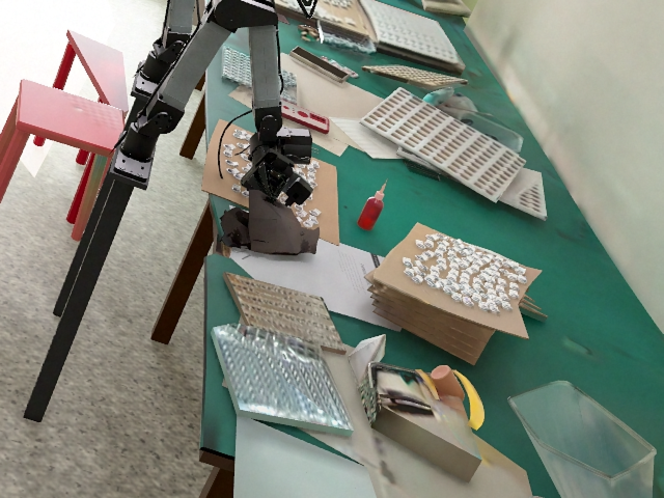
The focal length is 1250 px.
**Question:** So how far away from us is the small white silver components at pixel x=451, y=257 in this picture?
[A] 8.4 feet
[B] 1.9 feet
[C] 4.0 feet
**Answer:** A

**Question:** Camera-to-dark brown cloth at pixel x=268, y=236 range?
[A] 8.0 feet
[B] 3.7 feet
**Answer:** A

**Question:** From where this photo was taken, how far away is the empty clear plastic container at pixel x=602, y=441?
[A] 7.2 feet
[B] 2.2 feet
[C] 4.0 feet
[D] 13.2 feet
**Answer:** A

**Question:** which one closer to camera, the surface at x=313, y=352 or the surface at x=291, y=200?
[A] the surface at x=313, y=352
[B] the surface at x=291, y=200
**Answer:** A

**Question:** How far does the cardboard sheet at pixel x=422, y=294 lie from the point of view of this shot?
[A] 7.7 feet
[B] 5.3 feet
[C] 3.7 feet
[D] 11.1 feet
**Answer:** A

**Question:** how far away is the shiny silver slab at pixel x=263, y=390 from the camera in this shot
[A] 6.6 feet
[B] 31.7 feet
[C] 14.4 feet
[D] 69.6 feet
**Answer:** A

